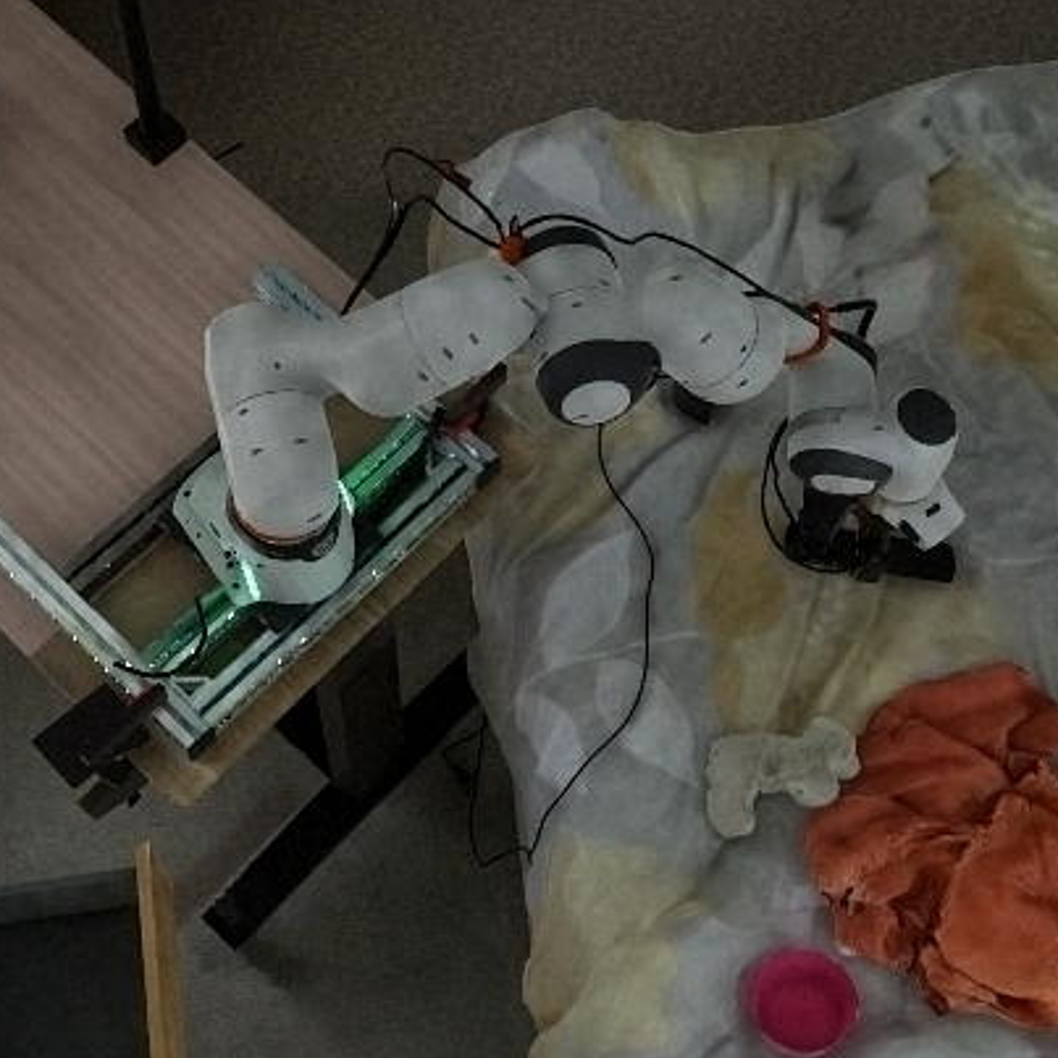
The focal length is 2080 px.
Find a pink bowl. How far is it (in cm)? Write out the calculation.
Location: (823, 1004)
Opposite edges: (763, 963), (842, 1041)
Size in the image = √((842 − 763)² + (1041 − 963)²) = 111 px
Real size ≈ 11.8 cm
Distance from the camera = focal length × real size ÷ size in the image = 2080 × 11.8 ÷ 111 = 221.1 cm
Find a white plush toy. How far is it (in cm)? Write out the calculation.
Location: (770, 770)
Opposite edges: (709, 791), (858, 758)
Size in the image = √((858 − 709)² + (791 − 758)²) = 153 px
Real size ≈ 17.6 cm
Distance from the camera = focal length × real size ÷ size in the image = 2080 × 17.6 ÷ 153 = 239.3 cm
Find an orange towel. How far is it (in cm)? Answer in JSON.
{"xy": [998, 943], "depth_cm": 225.4}
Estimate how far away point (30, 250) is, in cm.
265.1
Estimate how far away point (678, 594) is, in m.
2.522
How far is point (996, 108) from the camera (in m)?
2.816
